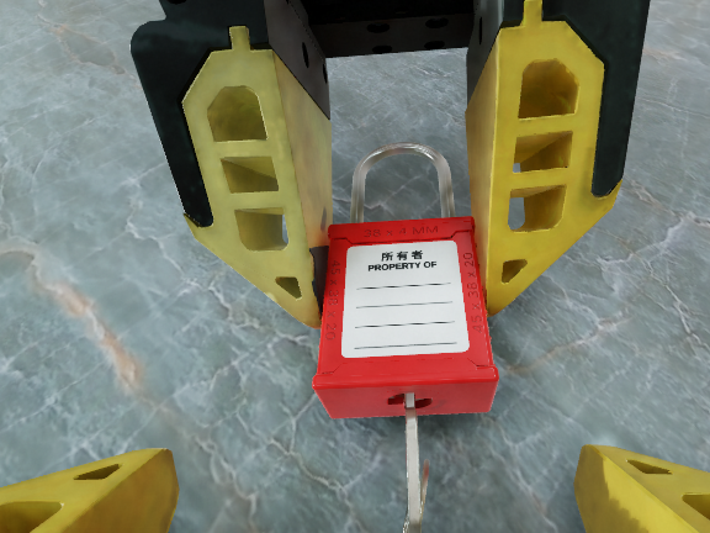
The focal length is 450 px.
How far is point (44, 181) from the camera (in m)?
0.18
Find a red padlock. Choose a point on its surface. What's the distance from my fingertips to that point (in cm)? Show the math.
Where the fingertips would meet: at (381, 464), depth ≈ 9.2 cm
Red padlock: at (424, 302), depth ≈ 10.0 cm
Ahead = object depth - fingertip depth = 10.0 - 9.2 = 0.8 cm
Right of the fingertips ≈ 0.9 cm
Down from the fingertips ≈ -3.3 cm
Total distance = √(ahead² + right² + down²) = √(0.8² + 0.9² + (-3.3)²) = 3.5 cm
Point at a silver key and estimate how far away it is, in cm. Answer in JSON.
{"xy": [411, 428], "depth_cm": 8.2}
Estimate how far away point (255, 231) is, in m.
0.11
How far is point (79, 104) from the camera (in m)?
0.21
